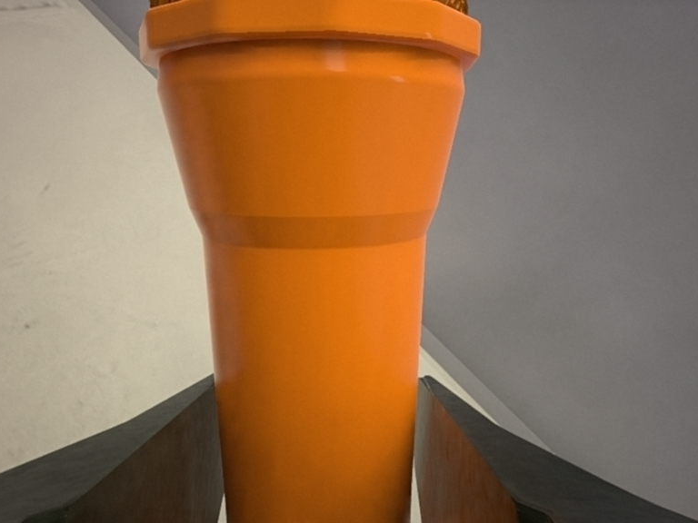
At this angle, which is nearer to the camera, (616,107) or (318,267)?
(318,267)

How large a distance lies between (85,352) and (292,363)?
375 mm

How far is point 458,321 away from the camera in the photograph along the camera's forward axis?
610mm

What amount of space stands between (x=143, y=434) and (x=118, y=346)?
14.94 inches

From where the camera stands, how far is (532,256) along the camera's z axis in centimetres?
53.5

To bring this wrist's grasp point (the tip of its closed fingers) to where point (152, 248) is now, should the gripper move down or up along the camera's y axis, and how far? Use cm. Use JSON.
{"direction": "up", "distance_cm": 3.2}

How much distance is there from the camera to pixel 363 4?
0.06m

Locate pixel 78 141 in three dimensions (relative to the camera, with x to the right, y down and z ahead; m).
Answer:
(-0.246, -0.109, 0.505)

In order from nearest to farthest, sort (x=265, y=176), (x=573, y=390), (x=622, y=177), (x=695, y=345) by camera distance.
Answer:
(x=265, y=176) < (x=622, y=177) < (x=695, y=345) < (x=573, y=390)

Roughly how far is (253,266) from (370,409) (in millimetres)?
28

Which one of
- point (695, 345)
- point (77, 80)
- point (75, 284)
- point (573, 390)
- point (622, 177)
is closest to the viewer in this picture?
point (75, 284)

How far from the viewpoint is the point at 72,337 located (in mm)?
403

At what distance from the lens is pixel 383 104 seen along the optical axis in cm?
6.9

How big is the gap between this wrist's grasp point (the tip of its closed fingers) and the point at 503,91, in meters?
0.43

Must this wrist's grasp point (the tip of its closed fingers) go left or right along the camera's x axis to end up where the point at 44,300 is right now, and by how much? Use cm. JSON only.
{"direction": "left", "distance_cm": 21.8}

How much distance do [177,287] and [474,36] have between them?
435 mm

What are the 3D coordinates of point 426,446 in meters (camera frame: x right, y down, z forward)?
(0.014, 0.033, 0.098)

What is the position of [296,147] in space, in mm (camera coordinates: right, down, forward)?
(-7, -14, 69)

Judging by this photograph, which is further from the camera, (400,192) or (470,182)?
(470,182)

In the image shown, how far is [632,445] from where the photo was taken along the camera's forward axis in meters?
0.58

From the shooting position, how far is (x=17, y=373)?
1.214ft

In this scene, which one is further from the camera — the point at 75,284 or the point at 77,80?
the point at 77,80

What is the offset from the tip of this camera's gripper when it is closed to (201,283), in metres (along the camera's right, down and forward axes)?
(-0.125, -0.001, 0.382)

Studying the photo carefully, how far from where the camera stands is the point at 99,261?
44.9 cm

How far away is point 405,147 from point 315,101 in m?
0.01

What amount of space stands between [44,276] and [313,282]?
40.8 centimetres

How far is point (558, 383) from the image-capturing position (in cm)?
58.9
